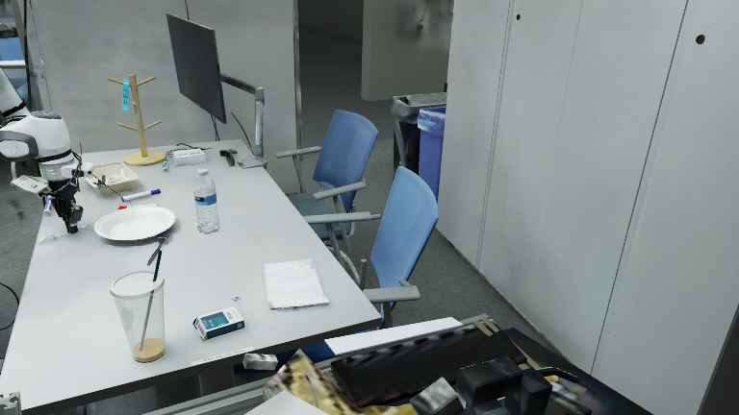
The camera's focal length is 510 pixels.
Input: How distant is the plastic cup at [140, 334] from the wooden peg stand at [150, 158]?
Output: ~1.29 metres
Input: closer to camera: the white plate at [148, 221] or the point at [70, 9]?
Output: the white plate at [148, 221]
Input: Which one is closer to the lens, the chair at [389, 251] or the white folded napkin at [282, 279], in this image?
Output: the white folded napkin
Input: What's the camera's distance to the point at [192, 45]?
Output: ~2.16 metres
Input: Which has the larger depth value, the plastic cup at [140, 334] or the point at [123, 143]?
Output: the point at [123, 143]
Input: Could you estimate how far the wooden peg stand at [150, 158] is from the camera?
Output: ~2.10 metres
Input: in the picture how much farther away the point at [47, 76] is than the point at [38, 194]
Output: ~1.14 metres
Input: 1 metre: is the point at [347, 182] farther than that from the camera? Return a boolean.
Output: true
